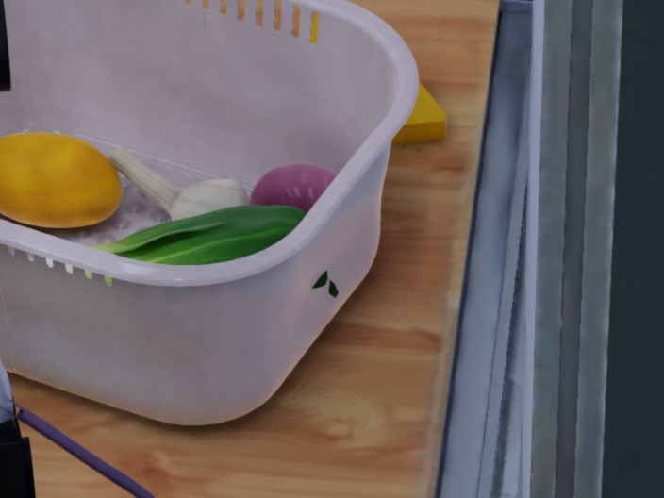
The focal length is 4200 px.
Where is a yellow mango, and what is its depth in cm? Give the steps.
Position in the image: (62, 170)
Edges: (49, 227), (55, 134)
Apparent span = sqrt((55 - 49)**2 + (227 - 134)**2) = 93 px
True span ~ 5.9 cm
Depth = focal length * true span / apparent span = 4200 * 5.9 / 93 = 266.5 cm
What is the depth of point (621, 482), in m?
3.55
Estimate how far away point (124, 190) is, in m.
2.68
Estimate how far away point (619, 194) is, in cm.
385.0
